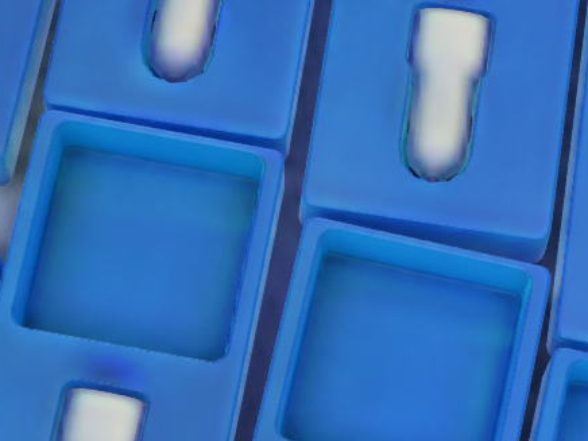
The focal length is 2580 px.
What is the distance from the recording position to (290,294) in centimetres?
80.1

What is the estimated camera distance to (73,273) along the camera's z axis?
824 mm

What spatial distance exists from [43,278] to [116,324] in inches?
1.10

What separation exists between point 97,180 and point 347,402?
109 millimetres

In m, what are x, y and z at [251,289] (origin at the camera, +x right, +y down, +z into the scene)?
(-0.013, 0.021, 0.801)

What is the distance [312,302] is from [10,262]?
9.7 cm

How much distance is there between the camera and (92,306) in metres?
0.82

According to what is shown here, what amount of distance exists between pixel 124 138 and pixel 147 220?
0.091ft

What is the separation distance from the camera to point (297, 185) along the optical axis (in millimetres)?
838

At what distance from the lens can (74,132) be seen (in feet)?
2.72

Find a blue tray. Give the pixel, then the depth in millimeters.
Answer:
(364, 354), 817 millimeters

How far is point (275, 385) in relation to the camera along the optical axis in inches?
31.13

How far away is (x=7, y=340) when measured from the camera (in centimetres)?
79.4

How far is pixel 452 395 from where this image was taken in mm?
813

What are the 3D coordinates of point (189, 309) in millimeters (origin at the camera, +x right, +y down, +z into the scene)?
(-33, 28, 820)
